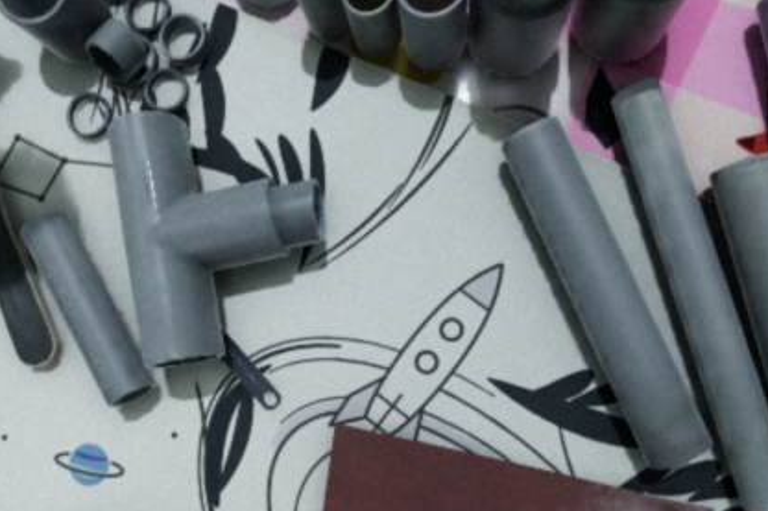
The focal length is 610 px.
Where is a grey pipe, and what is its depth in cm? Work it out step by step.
Pixel: (67, 266)
Edges: (41, 214), (134, 400)
Size in pixels = sqrt((134 - 41)^2 + (400 - 214)^2) = 208 px
True size: about 9.1 cm
Depth = focal length * true size / size in pixels = 610 * 9.1 / 208 = 26.7 cm
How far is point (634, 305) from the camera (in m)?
0.23
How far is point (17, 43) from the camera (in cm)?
29.6
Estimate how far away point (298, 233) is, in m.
0.25
